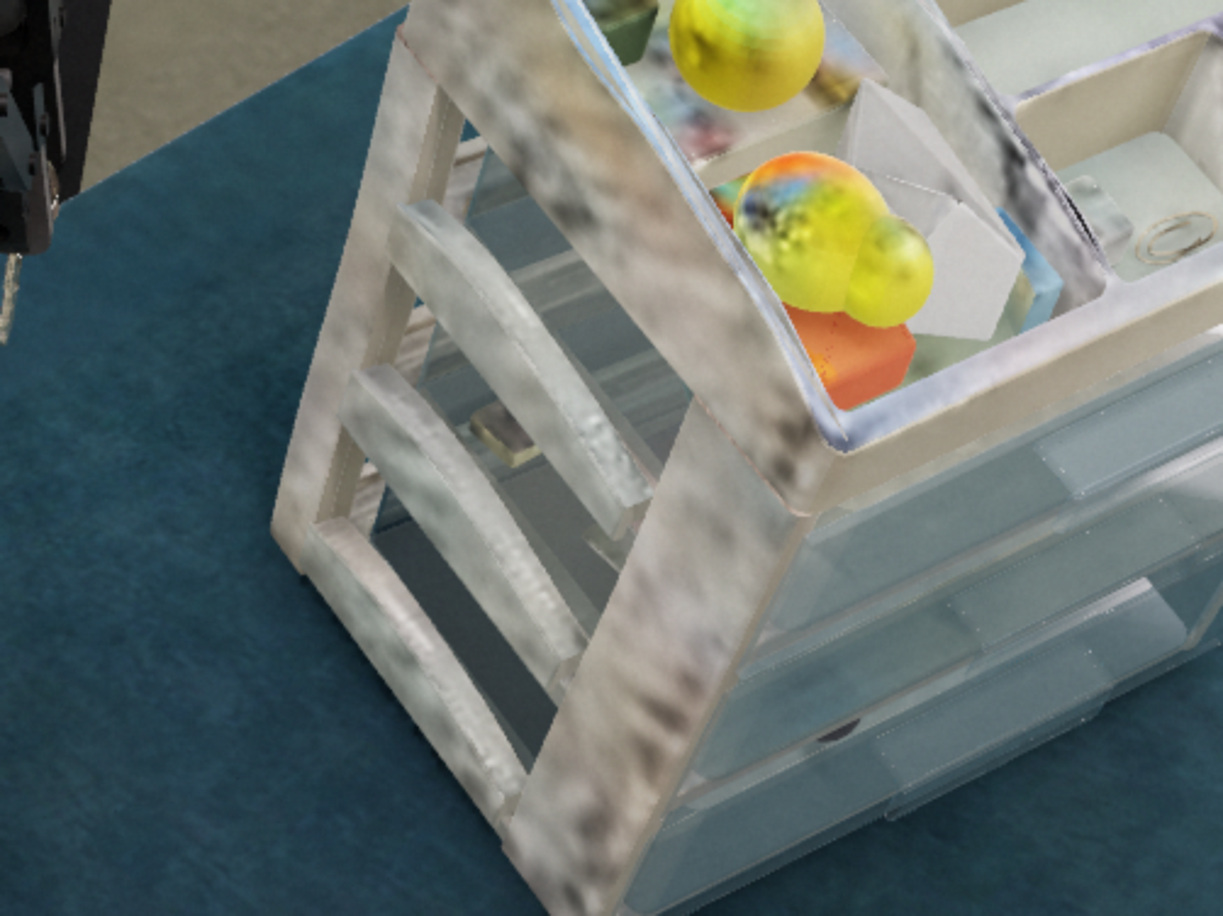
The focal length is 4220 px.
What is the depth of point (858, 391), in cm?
89.8
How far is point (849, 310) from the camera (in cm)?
88.5
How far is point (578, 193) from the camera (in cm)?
91.1
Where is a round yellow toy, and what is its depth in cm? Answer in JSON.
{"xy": [736, 20], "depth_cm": 90.6}
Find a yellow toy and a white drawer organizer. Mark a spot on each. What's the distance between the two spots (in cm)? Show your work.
Yellow toy: at (822, 242), depth ≈ 87.6 cm
White drawer organizer: at (741, 693), depth ≈ 92.8 cm
Offset across the image ≈ 10.2 cm
Depth offset = 92.8 - 87.6 = 5.2 cm
Distance = √(offset across the image² + depth offset²) = √(10.2² + 5.2²) = 11.4 cm
